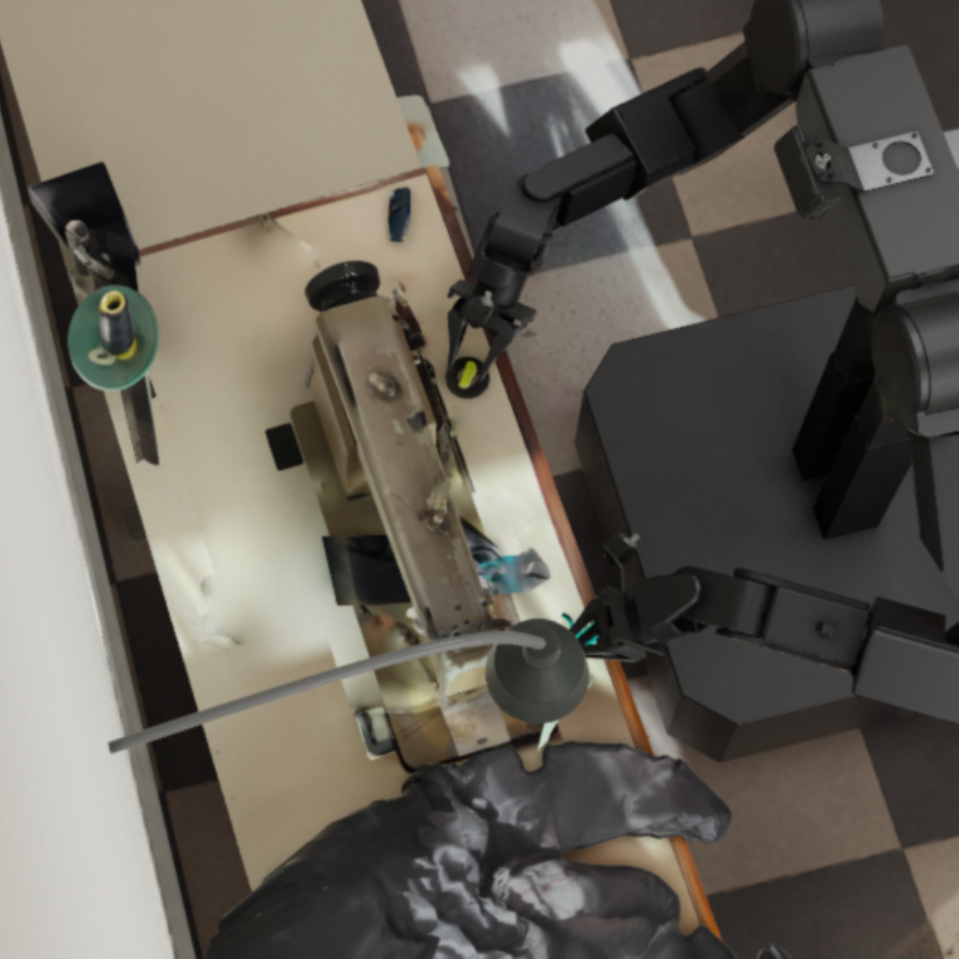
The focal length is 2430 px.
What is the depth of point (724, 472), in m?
3.535
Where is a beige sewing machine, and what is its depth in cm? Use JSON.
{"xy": [355, 390], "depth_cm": 277.6}
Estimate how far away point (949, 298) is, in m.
2.506
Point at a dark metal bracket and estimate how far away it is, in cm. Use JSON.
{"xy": [138, 430], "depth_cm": 295.0}
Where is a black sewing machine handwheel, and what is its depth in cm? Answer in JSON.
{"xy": [334, 285], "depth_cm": 284.9}
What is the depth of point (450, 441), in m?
2.986
